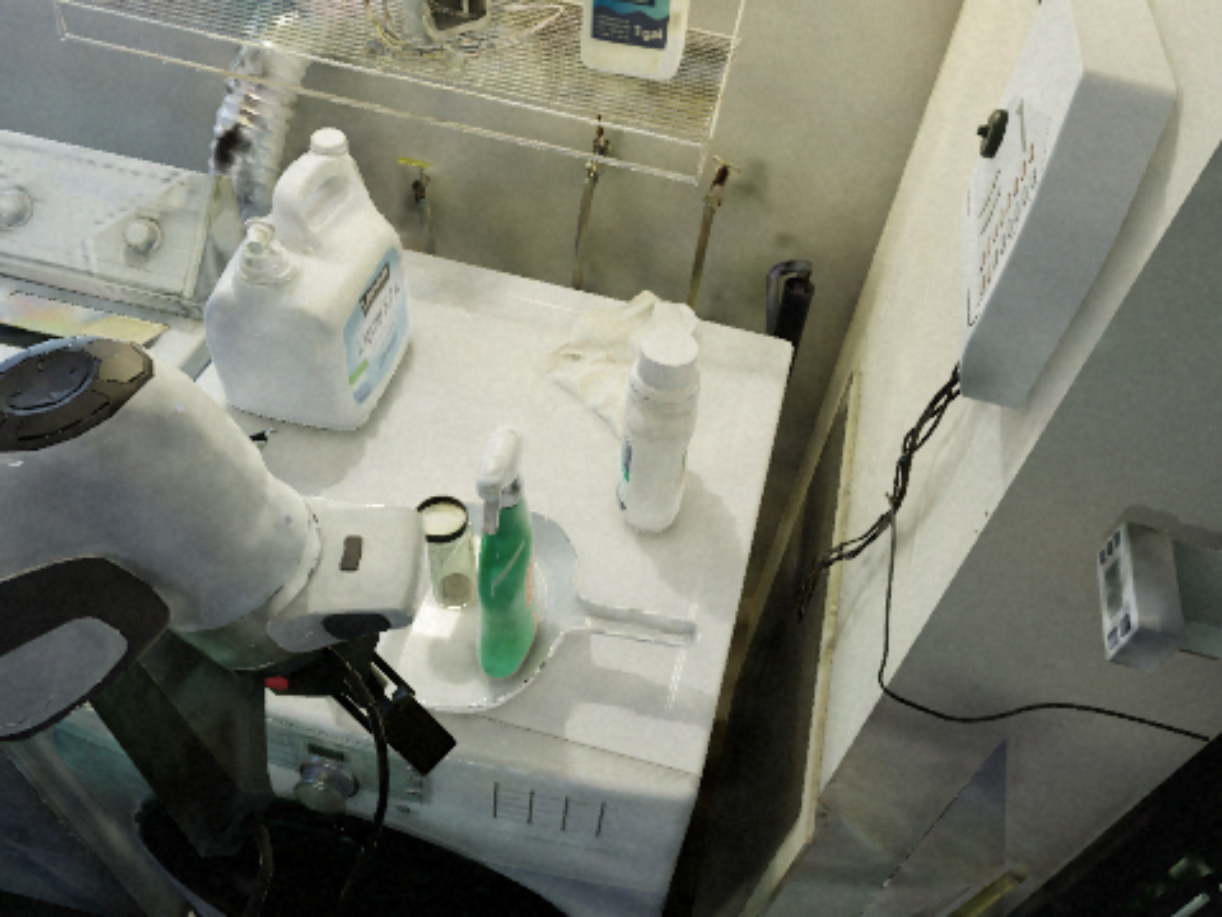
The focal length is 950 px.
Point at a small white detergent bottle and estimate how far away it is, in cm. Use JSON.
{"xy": [658, 469], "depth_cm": 99.1}
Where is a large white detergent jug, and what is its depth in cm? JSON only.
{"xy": [291, 373], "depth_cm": 102.6}
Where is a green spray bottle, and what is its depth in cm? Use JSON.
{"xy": [507, 615], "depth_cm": 85.0}
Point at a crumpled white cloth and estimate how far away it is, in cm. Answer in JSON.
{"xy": [604, 327], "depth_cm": 123.5}
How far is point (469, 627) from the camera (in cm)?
94.2
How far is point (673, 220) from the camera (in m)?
1.55
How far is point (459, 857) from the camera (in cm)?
95.8
